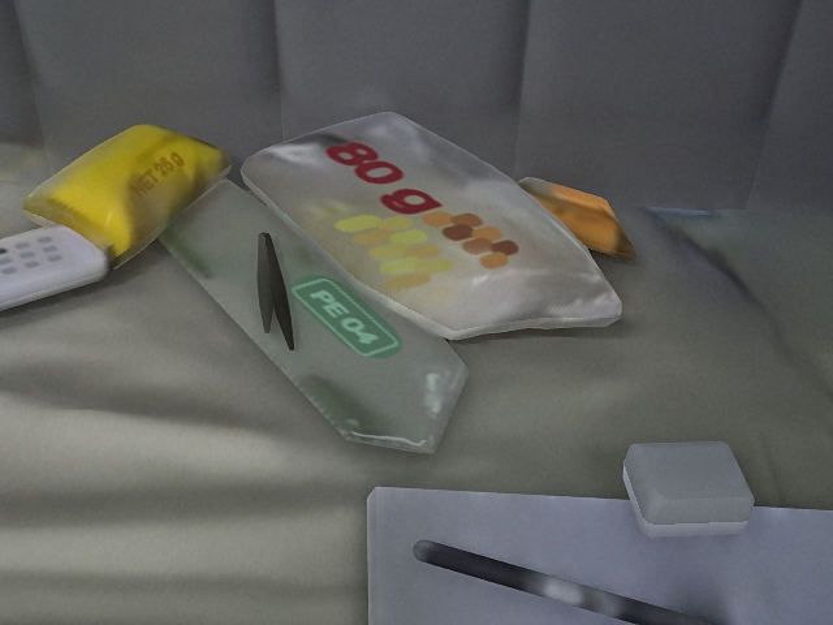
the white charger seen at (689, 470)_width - 5 centimetres
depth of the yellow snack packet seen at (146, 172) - 58 centimetres
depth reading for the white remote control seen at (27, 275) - 53 centimetres
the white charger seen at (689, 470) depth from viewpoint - 42 centimetres
